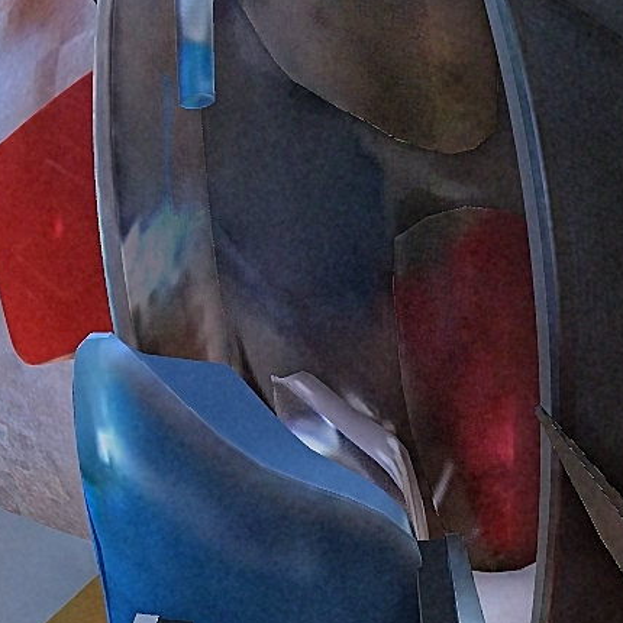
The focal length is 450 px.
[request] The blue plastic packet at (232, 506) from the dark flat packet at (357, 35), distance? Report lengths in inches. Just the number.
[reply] 8.4
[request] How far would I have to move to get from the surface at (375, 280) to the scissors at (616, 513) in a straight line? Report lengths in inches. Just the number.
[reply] 6.5
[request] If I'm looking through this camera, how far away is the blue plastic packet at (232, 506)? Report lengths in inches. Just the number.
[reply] 3.3
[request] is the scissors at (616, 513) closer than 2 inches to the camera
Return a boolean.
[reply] false
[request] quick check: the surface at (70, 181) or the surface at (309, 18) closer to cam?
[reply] surface at (309, 18)
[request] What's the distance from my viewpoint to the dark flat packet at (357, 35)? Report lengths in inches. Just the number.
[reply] 7.7
